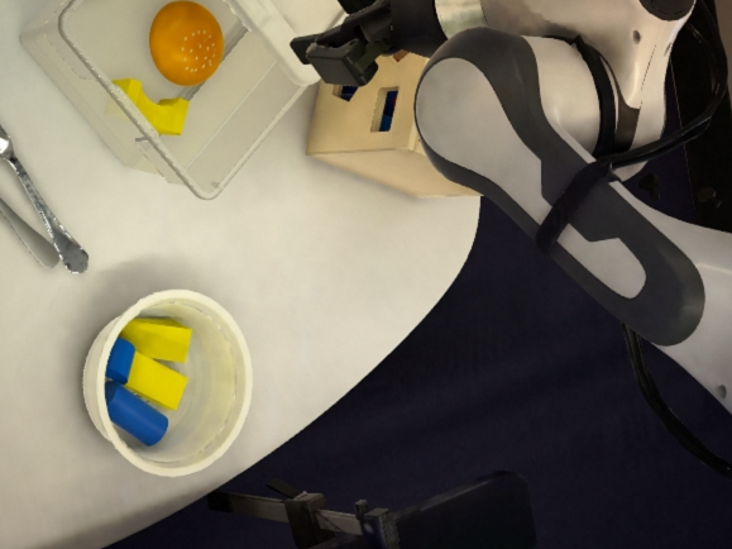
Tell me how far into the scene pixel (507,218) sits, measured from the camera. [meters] approx. 3.18m
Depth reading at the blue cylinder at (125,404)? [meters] approx. 1.85m
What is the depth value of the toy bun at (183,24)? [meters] approx. 1.89m
